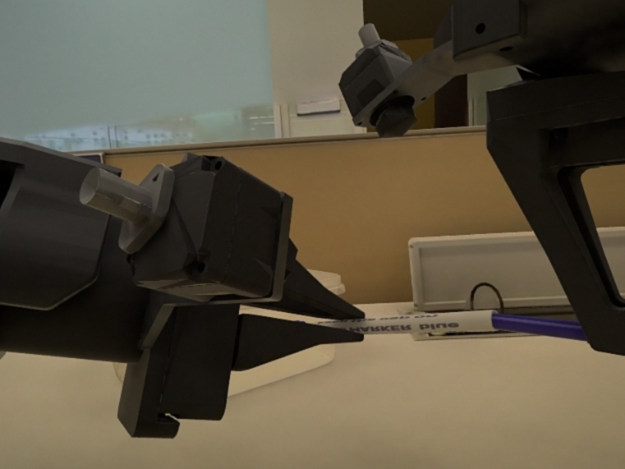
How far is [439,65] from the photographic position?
16.6 cm

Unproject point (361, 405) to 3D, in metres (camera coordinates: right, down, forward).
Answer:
(0.038, 0.131, 0.317)

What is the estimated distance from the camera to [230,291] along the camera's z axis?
0.286 feet

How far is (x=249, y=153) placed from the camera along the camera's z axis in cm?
68.0

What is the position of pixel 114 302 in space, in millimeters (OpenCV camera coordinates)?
(-66, 23, 140)

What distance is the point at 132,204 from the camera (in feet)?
0.268

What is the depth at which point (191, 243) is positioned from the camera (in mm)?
80

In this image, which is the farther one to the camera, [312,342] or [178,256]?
[312,342]

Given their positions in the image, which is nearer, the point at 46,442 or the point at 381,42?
the point at 381,42

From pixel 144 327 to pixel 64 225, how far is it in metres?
0.040

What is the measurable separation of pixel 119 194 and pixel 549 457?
0.272 meters

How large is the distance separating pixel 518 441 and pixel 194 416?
218 mm

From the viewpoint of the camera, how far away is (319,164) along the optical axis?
0.676 metres

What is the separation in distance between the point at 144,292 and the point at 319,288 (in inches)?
2.89

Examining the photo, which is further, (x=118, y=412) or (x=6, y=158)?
(x=118, y=412)

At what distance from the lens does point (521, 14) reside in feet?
0.340

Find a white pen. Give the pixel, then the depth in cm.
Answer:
(442, 326), 17.4 cm

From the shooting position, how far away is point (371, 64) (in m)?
0.181
